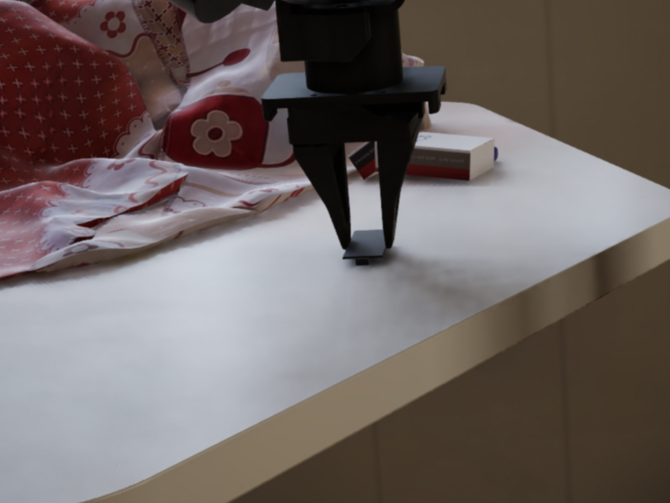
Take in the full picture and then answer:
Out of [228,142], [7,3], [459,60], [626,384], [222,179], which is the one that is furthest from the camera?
[626,384]

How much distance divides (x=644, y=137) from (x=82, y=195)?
1.118m

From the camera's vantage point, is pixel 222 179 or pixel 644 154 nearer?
pixel 222 179

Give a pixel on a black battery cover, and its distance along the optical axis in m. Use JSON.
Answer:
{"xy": [375, 242], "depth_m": 1.001}

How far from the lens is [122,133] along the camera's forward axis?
1357 mm

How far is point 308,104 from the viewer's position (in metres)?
0.944

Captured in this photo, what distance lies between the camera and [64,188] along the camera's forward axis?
1.182 meters

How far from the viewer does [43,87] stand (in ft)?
4.490

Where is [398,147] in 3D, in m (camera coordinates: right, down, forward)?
(0.036, -0.059, 0.943)

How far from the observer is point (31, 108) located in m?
1.356

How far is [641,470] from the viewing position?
2.221 m

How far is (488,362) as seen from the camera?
2148mm

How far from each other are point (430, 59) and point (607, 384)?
1.636 ft

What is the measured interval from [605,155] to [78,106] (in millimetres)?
924

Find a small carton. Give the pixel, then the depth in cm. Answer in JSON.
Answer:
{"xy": [429, 154], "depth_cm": 122.3}

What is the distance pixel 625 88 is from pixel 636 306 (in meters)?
0.288

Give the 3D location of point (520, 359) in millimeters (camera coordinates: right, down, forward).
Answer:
(242, 141, 2156)

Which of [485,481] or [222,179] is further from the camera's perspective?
[485,481]

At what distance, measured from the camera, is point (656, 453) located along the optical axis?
2220 millimetres
